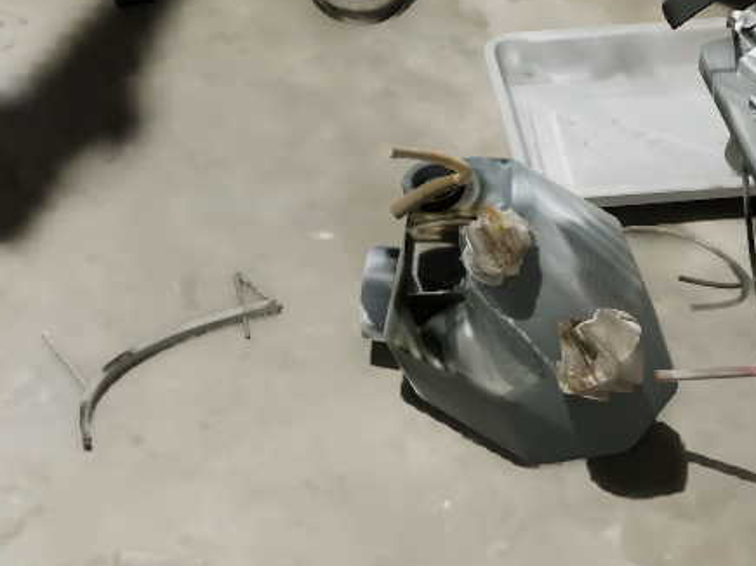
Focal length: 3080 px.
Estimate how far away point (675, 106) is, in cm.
296.8
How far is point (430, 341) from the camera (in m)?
2.620
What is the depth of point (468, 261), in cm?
257.2
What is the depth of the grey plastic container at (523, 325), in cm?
273.4
